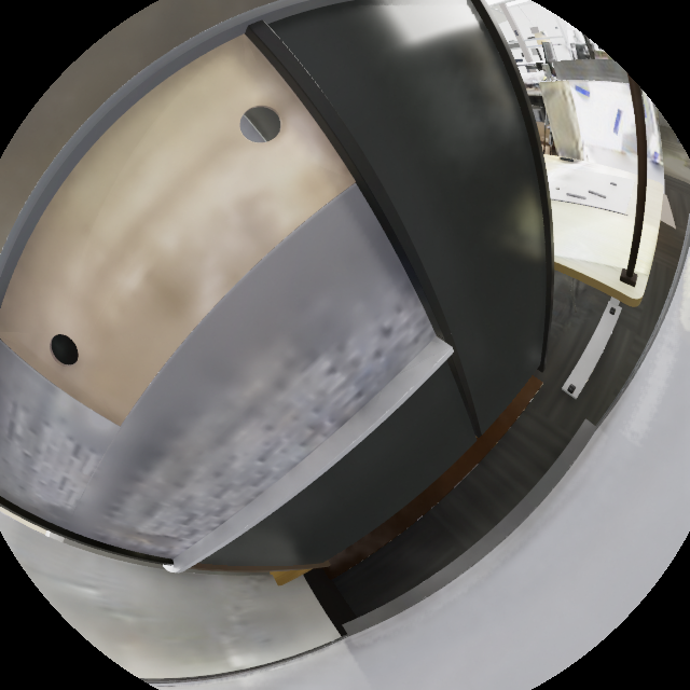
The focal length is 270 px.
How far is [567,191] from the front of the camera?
0.51 m

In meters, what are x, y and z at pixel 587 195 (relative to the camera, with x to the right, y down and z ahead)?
(0.693, -0.428, 0.465)

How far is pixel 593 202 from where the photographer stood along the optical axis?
443mm

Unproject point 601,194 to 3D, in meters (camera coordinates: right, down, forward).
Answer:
(0.722, -0.424, 0.428)

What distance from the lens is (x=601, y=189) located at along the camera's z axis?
44.3 centimetres

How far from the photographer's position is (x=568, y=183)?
525 mm

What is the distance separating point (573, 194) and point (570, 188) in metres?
0.06

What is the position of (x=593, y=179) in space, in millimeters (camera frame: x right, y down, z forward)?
(785, -523, 475)

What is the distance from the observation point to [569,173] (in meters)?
0.55

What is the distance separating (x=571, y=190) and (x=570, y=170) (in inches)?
6.33

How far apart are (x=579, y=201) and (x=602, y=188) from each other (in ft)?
0.45

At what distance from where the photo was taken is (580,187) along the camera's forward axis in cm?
49.3

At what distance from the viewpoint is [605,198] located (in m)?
0.42

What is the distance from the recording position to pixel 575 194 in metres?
0.48

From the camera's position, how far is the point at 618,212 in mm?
383
